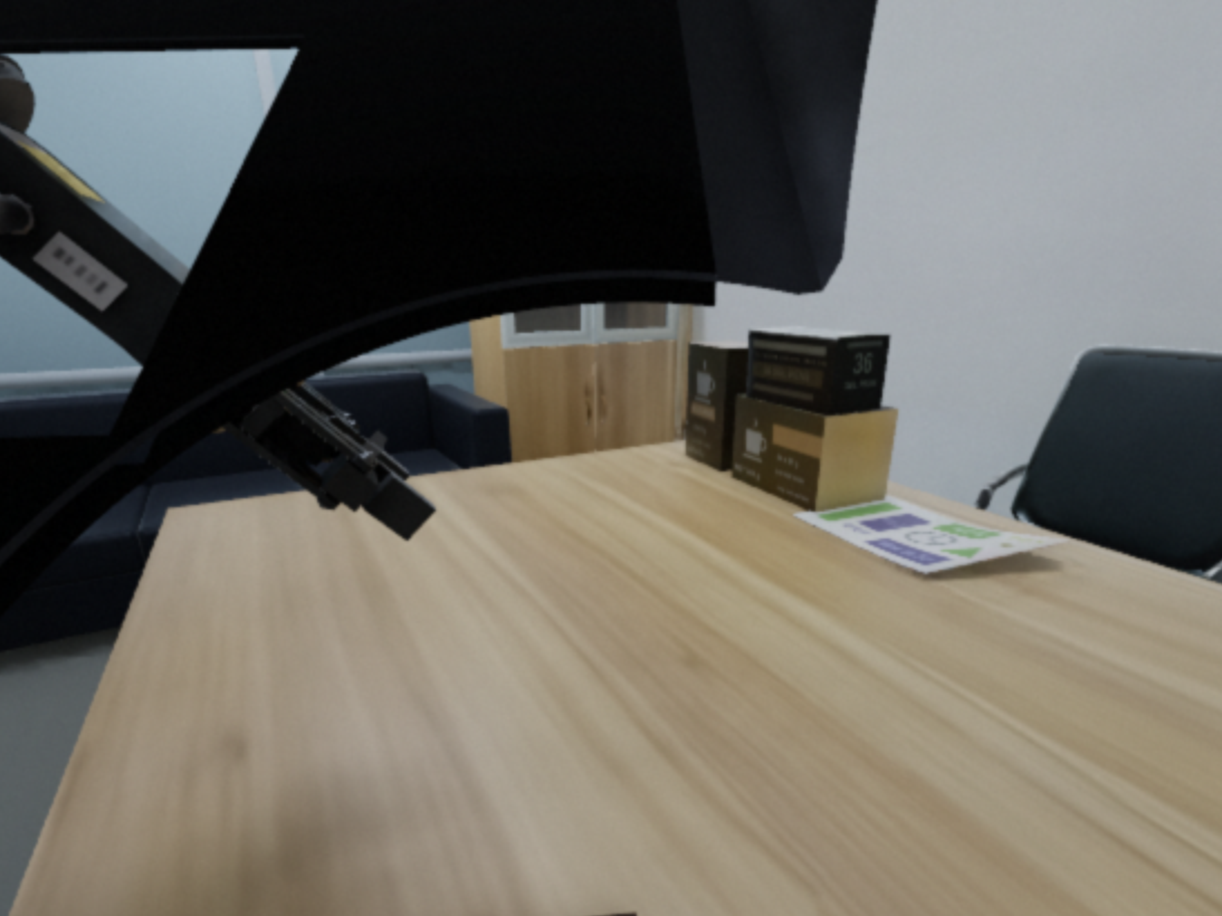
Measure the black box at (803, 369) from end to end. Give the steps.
Physical span: about 14.3 cm
Edge pixels: (748, 365), (884, 376)
Span in the image = sqrt((884 - 748)^2 + (376 - 365)^2) = 136 px
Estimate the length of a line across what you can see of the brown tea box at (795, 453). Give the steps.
Physical span: about 17.5 cm
Edge pixels: (733, 448), (890, 461)
Span in the image = sqrt((890 - 733)^2 + (461 - 448)^2) = 158 px
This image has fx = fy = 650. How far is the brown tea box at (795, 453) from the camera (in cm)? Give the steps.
Distance = focal length * physical span / span in the image = 650 * 17.5 / 158 = 72.0 cm
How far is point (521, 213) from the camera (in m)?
0.018
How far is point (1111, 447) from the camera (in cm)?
133.7
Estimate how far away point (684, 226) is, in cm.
1.7
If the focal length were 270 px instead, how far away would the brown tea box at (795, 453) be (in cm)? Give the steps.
Distance = focal length * physical span / span in the image = 270 * 17.5 / 158 = 29.9 cm
